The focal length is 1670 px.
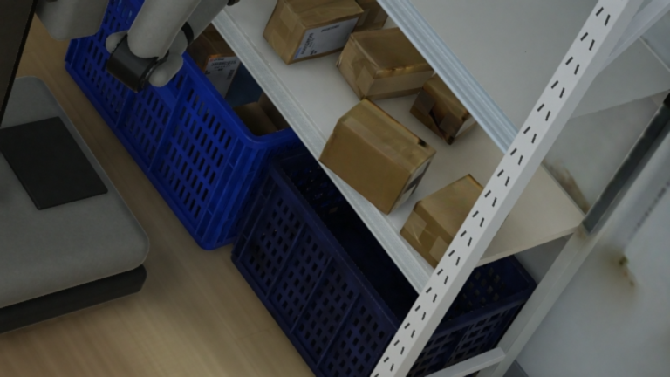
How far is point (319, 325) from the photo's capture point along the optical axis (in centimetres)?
322.3

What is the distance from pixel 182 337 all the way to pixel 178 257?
0.199 meters

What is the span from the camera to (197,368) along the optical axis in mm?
3176

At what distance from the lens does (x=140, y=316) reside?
10.544ft

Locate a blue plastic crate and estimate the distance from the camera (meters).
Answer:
(245,165), 3.216 meters

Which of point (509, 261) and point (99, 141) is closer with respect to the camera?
point (509, 261)

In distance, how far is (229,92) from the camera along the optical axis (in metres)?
3.437

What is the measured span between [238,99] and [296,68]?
1.228 ft

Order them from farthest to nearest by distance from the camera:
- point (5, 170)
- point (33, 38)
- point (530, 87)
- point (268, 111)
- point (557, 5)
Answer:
point (33, 38) → point (268, 111) → point (5, 170) → point (557, 5) → point (530, 87)

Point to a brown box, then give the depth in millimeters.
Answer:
[388,160], 2840 millimeters

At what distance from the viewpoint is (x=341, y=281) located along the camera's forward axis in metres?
3.137

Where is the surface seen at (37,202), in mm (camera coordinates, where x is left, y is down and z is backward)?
(540, 25, -3035)

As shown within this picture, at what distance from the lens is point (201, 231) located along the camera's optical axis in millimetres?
3379

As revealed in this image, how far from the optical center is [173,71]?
105.06 inches

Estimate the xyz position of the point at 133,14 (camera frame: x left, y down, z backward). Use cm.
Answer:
(40.6, -35.0, -336.2)

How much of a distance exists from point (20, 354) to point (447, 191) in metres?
0.844

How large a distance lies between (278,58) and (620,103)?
0.673 m

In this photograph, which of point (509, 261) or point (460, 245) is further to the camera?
point (509, 261)

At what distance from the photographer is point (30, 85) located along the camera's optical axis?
3.238 meters
